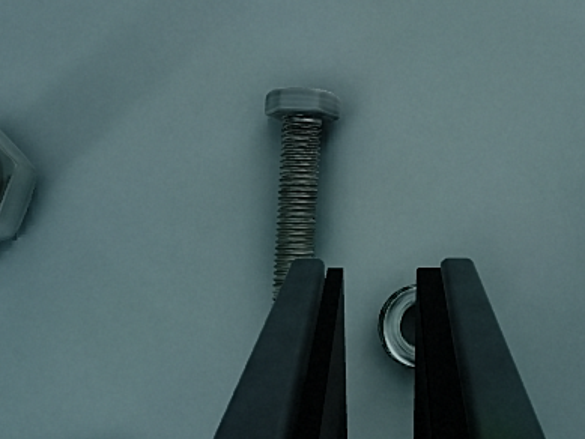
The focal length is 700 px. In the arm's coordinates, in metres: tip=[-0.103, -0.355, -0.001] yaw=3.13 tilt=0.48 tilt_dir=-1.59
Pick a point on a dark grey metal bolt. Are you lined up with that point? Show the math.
Dark grey metal bolt: pixel (295, 105)
Spot straight below the gripper: (384, 338)
Error right in the image ~ -0.021 m
Error up in the image ~ 0.054 m
Image right, in the arm's axes = (cos(yaw), sin(yaw)) = (cos(3.13), sin(3.13)) = (-1.000, 0.012)
Image up, in the arm's axes = (-sin(yaw), cos(yaw)) = (-0.012, -1.000)
Move = error right * image right + error up * image up = -0.021 * (-1.000, 0.012) + 0.054 * (-0.012, -1.000) = (0.020, -0.054) m
Goal = tip + move = (-0.103, -0.355) + (0.020, -0.054) = (-0.083, -0.409) m
Distance to move = sqrt(0.020**2 + (-0.054)**2) = 0.058 m
Lined up (within 0.02 m)? 0.058 >= 0.02, so no
